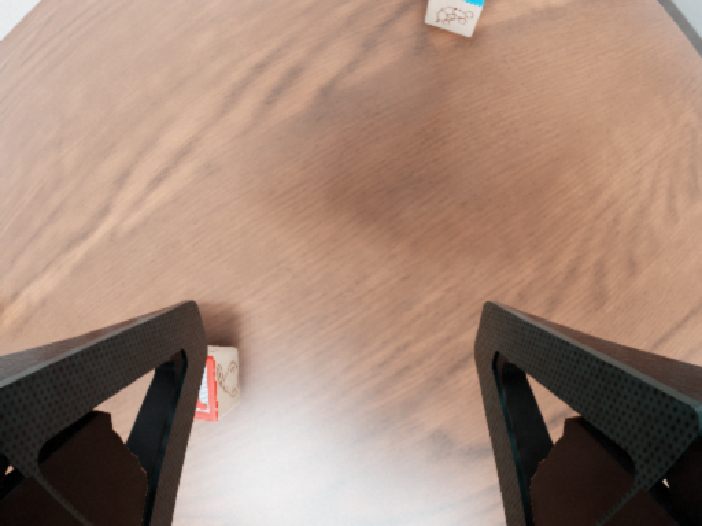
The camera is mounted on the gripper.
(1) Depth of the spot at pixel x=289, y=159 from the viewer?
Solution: 0.181 m
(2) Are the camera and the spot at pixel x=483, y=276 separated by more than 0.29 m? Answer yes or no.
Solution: no
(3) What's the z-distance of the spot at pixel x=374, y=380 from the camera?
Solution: 0.169 m
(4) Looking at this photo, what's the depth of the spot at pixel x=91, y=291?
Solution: 0.181 m
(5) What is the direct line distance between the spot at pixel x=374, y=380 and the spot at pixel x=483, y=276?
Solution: 0.075 m
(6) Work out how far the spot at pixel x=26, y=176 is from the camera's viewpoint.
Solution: 0.193 m
